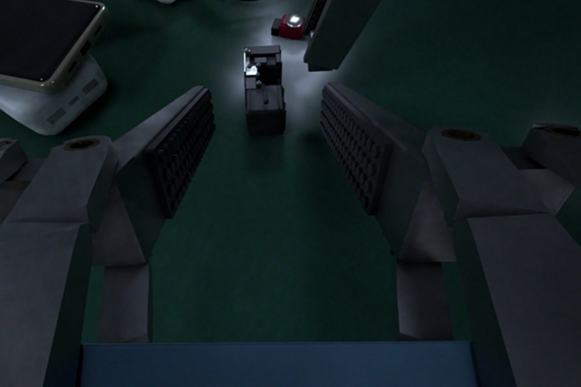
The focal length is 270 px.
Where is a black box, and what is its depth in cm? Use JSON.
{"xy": [266, 109], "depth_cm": 16.9}
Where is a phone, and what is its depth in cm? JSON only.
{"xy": [56, 42], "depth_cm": 17.8}
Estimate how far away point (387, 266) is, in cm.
15.6
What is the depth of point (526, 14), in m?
0.229
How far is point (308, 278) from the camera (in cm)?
15.5
